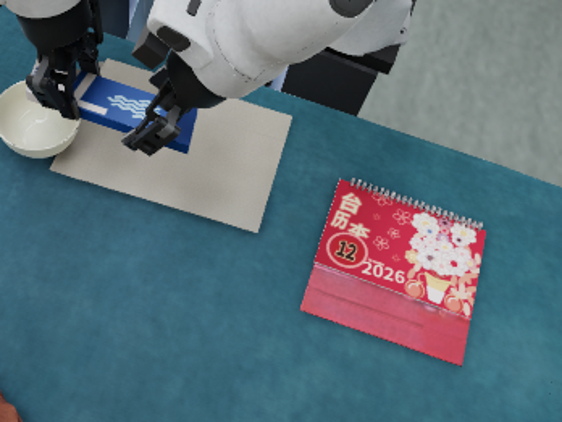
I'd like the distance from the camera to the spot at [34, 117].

93.7cm

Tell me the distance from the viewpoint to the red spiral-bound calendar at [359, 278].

92.9cm

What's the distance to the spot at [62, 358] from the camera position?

80.1cm

